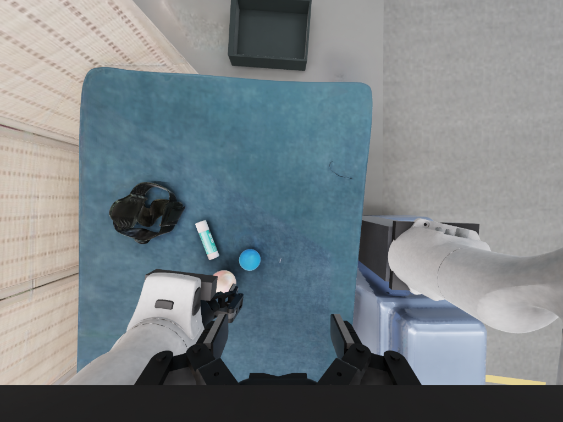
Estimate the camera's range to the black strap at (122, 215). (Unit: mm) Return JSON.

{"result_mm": 465}

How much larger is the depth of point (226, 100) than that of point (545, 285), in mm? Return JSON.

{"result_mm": 278}

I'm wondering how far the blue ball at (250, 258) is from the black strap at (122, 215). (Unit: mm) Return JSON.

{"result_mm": 307}

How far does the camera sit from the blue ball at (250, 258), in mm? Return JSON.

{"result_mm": 470}

